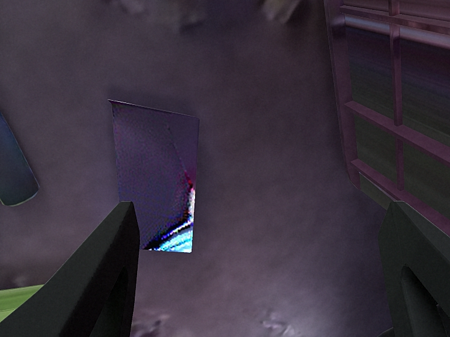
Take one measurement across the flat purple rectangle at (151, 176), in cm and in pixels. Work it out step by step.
Physical size ≈ 4.7 cm
Edges: (116, 174), (196, 179)
Apparent size = √((196 - 116)² + (179 - 174)²) = 80 px
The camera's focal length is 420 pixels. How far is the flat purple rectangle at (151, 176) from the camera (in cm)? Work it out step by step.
Distance from the camera = focal length × physical size / apparent size = 420 × 4.7 / 80 = 24.7 cm
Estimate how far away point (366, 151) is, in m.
0.265
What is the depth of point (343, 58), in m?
0.243
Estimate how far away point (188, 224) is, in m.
0.267
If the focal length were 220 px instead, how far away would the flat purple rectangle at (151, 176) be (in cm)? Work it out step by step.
Distance from the camera = focal length × physical size / apparent size = 220 × 4.7 / 80 = 12.9 cm
